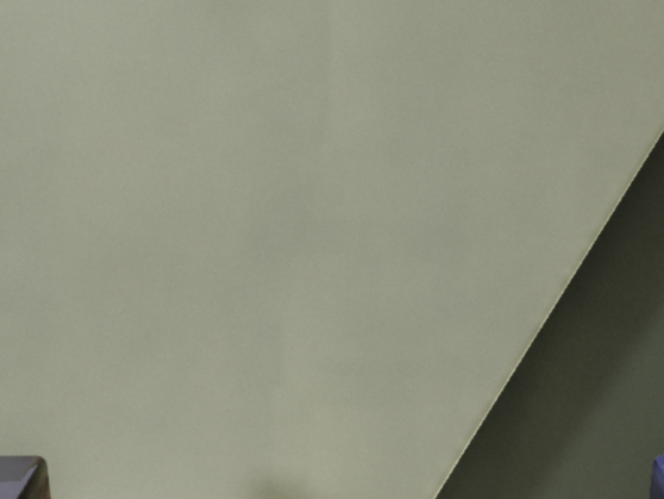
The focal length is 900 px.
(1) Guess how far point (39, 372) is from the lens. Round it.
Solution: 16 centimetres
(2) What distance separates point (107, 318) from the camera? Round it.
Solution: 15 centimetres
(3) What distance is point (223, 179) from the camera at? Round it.
Solution: 14 centimetres
(4) At what distance from the camera does point (163, 486) appear? Round it.
Solution: 16 centimetres
(5) What is the depth value of point (33, 257)? Round it.
Solution: 15 centimetres
(6) what is distance of point (36, 380) to the camera
Round it.
Solution: 16 centimetres
(7) Checking: how far is point (104, 248) from my camera right now? Round it.
Solution: 15 centimetres
